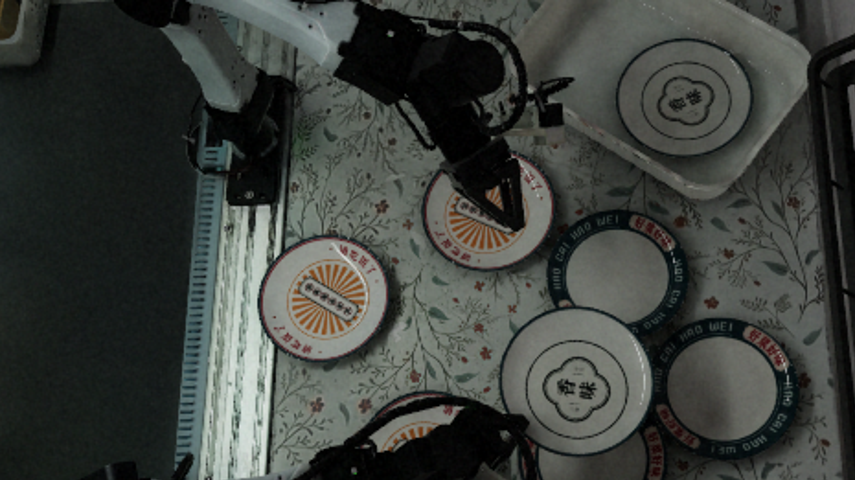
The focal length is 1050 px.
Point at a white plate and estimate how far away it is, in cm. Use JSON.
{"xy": [580, 370], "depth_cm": 122.8}
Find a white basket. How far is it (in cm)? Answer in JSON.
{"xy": [17, 50], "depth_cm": 151.5}
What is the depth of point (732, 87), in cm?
140.7
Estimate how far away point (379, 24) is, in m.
1.111
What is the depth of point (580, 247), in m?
1.371
